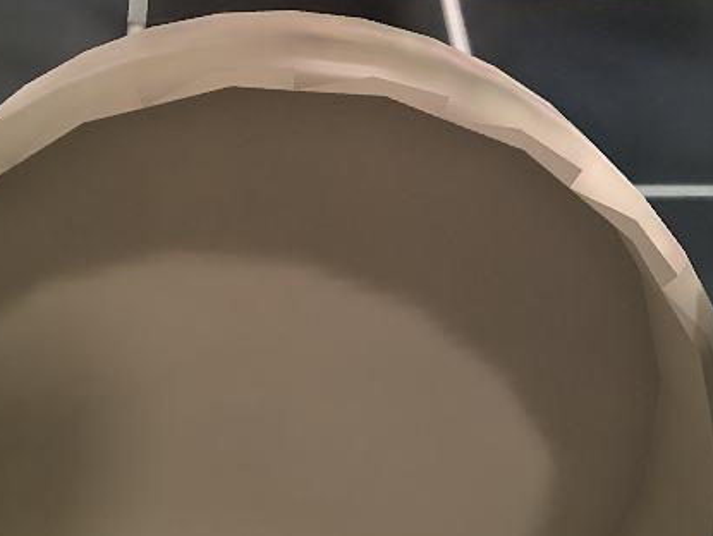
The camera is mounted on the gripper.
Input: Who is nearer to the camera, the surface at 294,256 or the surface at 78,16?
Output: The surface at 294,256.
Input: Can you measure the surface at 78,16 to the surface at 294,256 (centimetres)?
Output: Approx. 30.7 centimeters.
Input: I'd like the distance from the camera to the surface at 287,122. Give it in centimetres.
Output: Approx. 10.5 centimeters.
Input: The surface at 287,122 to the surface at 459,229, how far (centimetres)?
Output: Approx. 1.7 centimeters.
Input: Need depth of the surface at 179,236 from the camera. Give it in centimetres.
Output: Approx. 10.8 centimeters.
